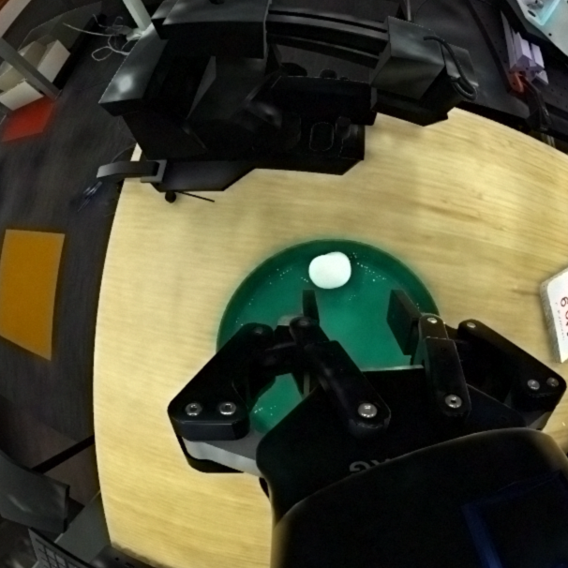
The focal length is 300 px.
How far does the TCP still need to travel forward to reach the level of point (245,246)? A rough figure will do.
0.09 m
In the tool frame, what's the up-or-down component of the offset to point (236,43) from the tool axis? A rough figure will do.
up by 0.16 m
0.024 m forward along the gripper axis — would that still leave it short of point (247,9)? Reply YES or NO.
NO
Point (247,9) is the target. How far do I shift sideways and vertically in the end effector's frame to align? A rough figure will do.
left by 0.06 m, up by 0.18 m
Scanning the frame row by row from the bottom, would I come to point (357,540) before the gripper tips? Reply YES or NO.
YES
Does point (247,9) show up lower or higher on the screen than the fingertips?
higher
